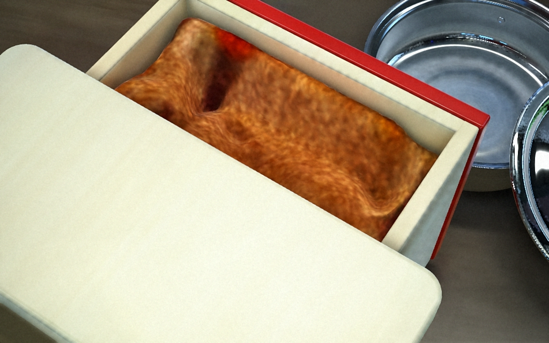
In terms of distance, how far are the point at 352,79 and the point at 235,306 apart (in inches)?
3.61

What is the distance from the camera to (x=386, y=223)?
0.273 m

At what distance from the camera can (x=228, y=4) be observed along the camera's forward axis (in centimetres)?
28.7

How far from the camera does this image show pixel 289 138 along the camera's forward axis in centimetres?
29.1

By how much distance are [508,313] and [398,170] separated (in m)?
0.094

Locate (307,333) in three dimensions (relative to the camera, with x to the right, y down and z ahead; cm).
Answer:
(0.8, 4.0, 21.1)

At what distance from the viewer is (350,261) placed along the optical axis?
222mm

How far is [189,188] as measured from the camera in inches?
9.17

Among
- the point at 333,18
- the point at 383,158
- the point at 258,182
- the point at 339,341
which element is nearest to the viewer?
the point at 339,341

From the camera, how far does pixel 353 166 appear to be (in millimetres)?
285

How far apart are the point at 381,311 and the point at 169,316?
0.053 metres

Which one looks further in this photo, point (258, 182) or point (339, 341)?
point (258, 182)

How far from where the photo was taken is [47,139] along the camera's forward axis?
24.1 cm

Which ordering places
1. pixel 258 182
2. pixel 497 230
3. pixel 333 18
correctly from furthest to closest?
1. pixel 333 18
2. pixel 497 230
3. pixel 258 182

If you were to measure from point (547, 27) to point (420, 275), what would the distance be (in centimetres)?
20.1

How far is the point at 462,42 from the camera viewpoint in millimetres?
407

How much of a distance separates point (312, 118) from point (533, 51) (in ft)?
0.517

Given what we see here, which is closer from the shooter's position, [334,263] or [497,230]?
[334,263]

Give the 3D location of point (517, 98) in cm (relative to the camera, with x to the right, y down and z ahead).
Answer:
(11.0, -3.3, 39.0)

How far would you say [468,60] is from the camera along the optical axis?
1.317 ft

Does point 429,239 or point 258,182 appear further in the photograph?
point 429,239

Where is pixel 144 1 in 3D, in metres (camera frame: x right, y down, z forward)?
(-0.063, -0.083, 0.419)

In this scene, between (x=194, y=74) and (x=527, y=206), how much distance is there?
134mm
